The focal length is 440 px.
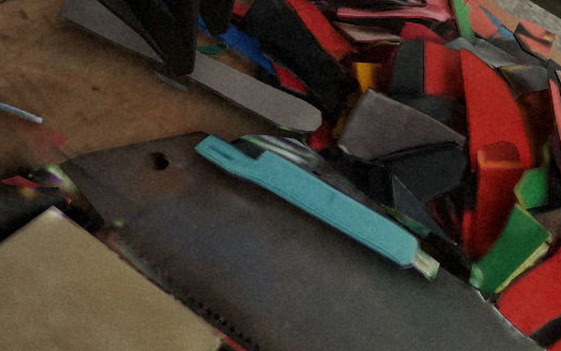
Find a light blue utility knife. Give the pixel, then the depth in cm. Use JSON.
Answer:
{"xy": [406, 253], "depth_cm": 22.2}

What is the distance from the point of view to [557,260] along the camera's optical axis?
23.3cm

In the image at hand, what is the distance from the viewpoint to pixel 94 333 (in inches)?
6.27

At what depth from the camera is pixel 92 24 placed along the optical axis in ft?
0.865

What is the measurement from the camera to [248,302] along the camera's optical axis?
0.643ft

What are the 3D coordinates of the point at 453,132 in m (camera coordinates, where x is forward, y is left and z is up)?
(0.255, -0.100, 0.025)

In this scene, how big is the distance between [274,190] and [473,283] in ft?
0.381

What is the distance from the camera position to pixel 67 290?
0.163 m

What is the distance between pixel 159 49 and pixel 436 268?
7.22 inches

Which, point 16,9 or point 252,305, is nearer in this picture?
point 252,305

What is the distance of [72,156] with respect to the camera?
22.4cm

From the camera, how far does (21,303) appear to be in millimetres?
154

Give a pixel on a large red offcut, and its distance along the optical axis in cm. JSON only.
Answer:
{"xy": [491, 119], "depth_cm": 26.5}

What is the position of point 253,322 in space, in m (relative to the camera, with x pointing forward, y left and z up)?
(0.191, 0.012, -0.064)

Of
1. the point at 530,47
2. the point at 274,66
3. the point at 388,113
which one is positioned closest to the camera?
the point at 388,113

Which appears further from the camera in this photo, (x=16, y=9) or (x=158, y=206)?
(x=16, y=9)

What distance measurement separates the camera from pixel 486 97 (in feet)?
0.879

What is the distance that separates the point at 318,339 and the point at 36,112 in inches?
7.03

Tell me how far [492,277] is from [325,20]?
0.651 feet

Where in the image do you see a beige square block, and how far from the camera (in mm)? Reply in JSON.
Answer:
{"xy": [81, 320], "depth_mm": 160}
